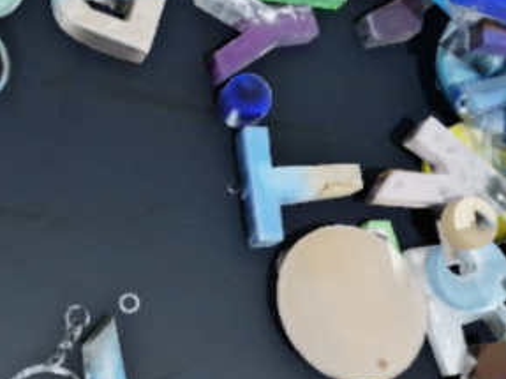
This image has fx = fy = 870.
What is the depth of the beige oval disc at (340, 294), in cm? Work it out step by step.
True size: about 5.9 cm
Endpoints: (292, 246), (410, 364)
Size in pixels = sqrt((410 - 292)^2 + (364 - 246)^2) = 167 px
Distance from the camera = focal length * true size / size in pixels = 870 * 5.9 / 167 = 30.7 cm
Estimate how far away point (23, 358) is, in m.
0.279
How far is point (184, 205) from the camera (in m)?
0.309
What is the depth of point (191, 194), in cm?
31.1
